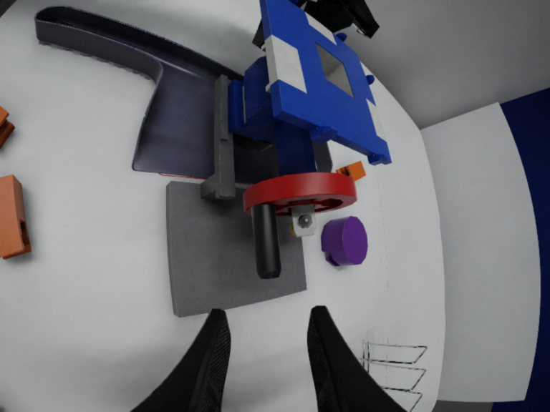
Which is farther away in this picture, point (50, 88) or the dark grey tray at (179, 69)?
dark grey tray at (179, 69)

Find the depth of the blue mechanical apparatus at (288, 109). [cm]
9.2

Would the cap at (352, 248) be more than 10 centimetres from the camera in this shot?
yes

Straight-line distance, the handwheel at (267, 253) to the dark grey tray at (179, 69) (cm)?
19.2

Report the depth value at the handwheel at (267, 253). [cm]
12.3

